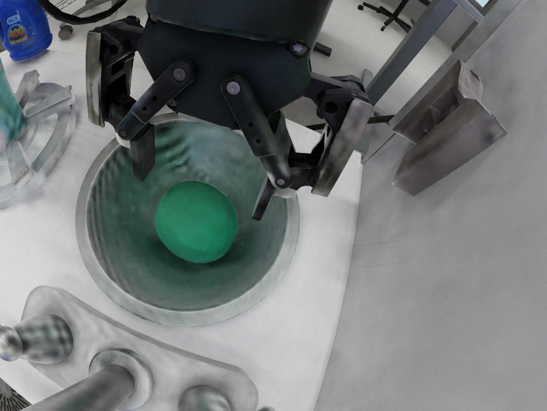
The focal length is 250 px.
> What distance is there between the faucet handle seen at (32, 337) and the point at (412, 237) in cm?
20.4 centimeters
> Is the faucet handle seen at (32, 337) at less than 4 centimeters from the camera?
No
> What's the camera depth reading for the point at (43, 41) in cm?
16.1 centimeters
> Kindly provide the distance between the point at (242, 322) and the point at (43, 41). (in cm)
37.7 centimeters
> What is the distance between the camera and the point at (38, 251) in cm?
11.8 centimeters
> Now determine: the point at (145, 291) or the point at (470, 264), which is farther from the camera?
The point at (145, 291)
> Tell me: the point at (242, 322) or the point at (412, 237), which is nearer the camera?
The point at (412, 237)
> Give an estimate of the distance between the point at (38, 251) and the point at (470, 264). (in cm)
24.9 centimeters
